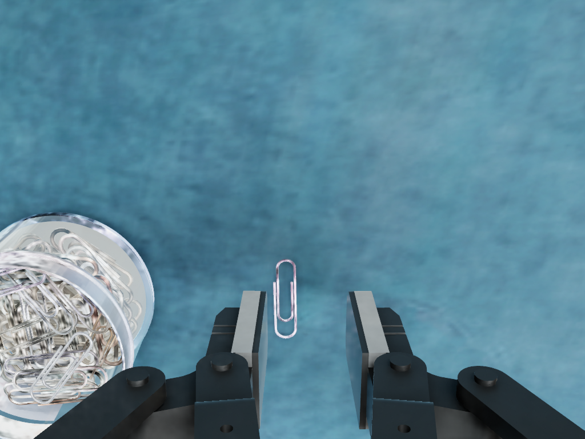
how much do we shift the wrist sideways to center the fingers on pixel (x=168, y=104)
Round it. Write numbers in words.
left four centimetres

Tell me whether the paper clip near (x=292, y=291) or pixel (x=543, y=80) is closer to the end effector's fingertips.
the paper clip near (x=292, y=291)

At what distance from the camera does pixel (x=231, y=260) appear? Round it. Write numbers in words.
twenty-two centimetres

